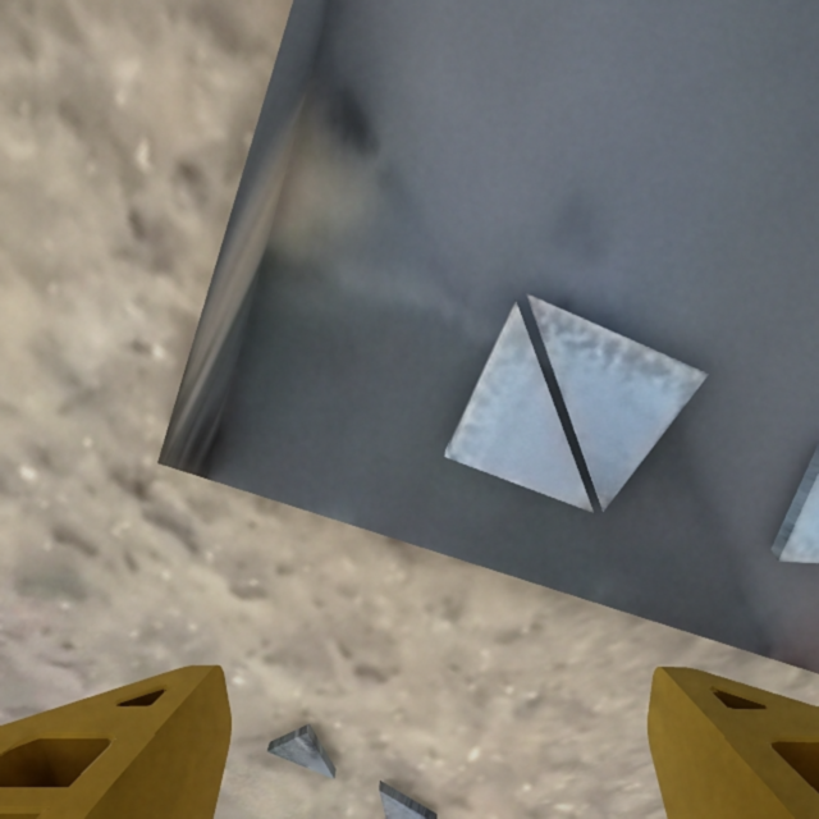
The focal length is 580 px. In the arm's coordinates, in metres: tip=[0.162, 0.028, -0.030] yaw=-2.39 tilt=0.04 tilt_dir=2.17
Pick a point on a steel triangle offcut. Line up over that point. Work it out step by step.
Steel triangle offcut: pixel (301, 744)
Spot straight below the gripper: (436, 539)
Offset right in the image ≈ -0.040 m
Offset up in the image ≈ -0.081 m
Image right, in the arm's axes = (cos(yaw), sin(yaw)) = (cos(-2.39), sin(-2.39)) = (-0.731, -0.683)
Image up, in the arm's axes = (-sin(yaw), cos(yaw)) = (0.683, -0.731)
Move = offset right × image right + offset up × image up = -0.040 × (-0.731, -0.683) + (-0.081) × (0.683, -0.731) = (-0.026, 0.087) m
Goal = tip + move = (0.162, 0.028) + (-0.026, 0.087) = (0.136, 0.115) m
Distance to move = √((-0.026)² + 0.087²) = 0.091 m
Already lined up (within 0.02 m)? 0.091 ≥ 0.02, so no
